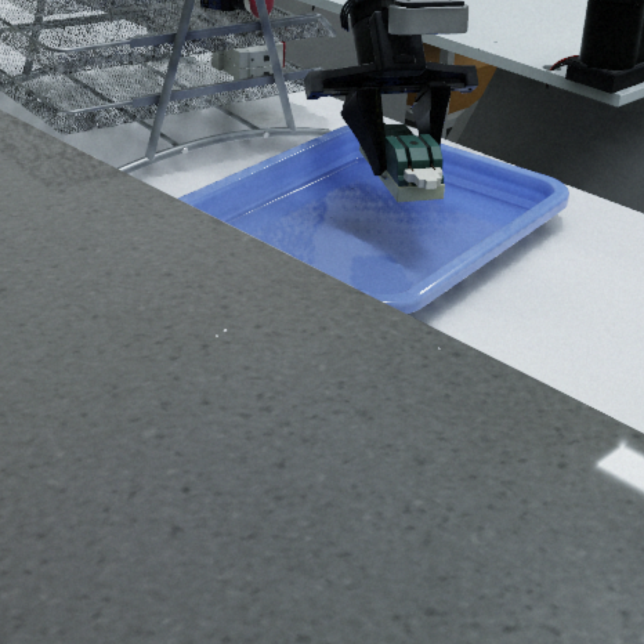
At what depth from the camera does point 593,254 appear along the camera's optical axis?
1.05 metres

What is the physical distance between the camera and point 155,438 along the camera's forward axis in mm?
610

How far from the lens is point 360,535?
55.0 centimetres

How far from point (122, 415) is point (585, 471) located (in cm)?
24.9

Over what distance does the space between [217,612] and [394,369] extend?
0.730 ft

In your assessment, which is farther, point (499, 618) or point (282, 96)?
point (282, 96)

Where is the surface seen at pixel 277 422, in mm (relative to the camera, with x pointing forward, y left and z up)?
(628, 24, -54)

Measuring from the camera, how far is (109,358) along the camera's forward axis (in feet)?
2.22

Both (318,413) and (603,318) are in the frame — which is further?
(603,318)

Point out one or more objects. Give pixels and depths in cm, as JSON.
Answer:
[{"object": "green electrical component", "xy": [426, 178], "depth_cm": 96.0}, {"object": "silver mesh rack", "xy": [177, 42], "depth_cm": 110.5}]

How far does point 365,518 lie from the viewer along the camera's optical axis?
0.56 m

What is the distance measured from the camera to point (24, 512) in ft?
1.82

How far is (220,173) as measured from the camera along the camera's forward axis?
116.9 cm

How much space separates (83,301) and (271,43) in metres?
0.52

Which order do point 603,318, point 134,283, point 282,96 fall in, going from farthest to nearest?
point 282,96, point 603,318, point 134,283

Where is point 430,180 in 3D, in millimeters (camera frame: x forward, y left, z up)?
(958, -90, 117)

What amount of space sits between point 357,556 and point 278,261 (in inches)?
11.85

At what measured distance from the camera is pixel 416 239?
1.05m
